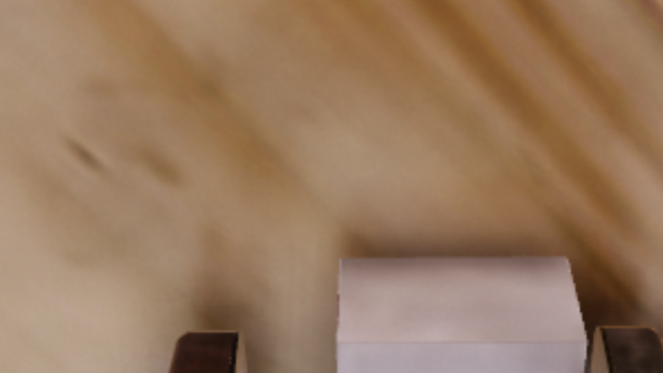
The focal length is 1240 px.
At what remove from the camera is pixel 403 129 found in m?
0.125

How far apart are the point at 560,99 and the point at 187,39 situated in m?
0.037

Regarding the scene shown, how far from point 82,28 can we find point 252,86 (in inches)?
0.68

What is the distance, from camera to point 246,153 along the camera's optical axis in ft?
0.417

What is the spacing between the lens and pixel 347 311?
0.124 m

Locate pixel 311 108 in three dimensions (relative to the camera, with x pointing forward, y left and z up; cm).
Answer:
(12.4, 0.2, 0.8)

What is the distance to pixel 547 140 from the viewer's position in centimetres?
12.5

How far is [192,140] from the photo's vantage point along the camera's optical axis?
12.6 centimetres

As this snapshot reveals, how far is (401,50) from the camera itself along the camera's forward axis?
0.121 metres

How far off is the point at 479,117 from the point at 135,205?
3.7cm

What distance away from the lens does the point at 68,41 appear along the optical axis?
0.121 metres

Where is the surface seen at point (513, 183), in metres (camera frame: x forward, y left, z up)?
(0.128, -0.019, 0.000)

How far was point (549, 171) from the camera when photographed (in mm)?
127

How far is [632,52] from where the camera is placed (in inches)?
4.72

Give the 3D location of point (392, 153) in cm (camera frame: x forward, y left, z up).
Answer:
(12.7, -0.6, 0.3)
